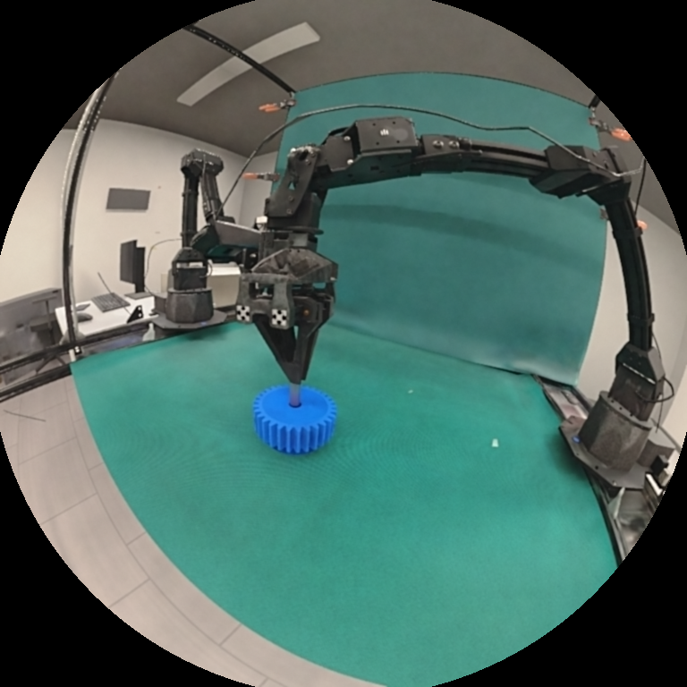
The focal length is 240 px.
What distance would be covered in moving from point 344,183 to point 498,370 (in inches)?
25.34

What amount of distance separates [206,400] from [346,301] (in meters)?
0.559

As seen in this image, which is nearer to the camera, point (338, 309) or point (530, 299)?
point (530, 299)

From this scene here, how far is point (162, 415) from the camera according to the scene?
0.848 ft

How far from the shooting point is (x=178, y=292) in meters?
0.479

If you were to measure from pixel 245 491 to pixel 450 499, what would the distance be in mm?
210

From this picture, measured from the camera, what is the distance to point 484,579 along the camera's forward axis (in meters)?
0.111

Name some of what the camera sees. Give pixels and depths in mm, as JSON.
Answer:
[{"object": "blue gear", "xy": [283, 423], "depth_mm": 236}]

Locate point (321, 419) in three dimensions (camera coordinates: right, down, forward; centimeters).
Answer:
(-2.4, 8.1, 25.3)

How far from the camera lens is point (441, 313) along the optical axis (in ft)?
2.190

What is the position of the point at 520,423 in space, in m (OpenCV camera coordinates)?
(0.325, 0.147, 0.351)

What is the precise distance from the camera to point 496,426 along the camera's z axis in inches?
13.51

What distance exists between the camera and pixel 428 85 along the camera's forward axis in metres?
0.459

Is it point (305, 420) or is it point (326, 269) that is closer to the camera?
point (326, 269)

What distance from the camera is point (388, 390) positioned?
17.04 inches

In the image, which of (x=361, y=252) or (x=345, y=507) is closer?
(x=345, y=507)

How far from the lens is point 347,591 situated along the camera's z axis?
0.113 metres

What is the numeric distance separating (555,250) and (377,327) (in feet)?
1.971
